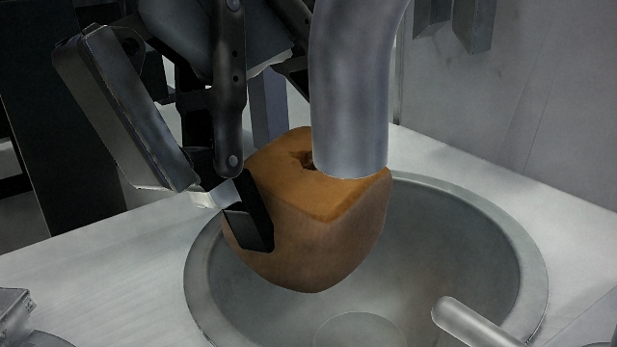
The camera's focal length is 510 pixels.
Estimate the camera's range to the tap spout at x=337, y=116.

116 mm

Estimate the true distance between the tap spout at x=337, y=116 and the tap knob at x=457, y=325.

55 mm

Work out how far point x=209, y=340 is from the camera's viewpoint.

195 mm

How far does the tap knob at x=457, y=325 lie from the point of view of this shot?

117 mm

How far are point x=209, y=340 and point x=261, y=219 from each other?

51 mm

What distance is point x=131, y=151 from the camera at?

172 mm

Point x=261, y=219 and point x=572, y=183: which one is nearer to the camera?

Point x=261, y=219

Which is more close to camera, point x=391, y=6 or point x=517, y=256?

Point x=391, y=6

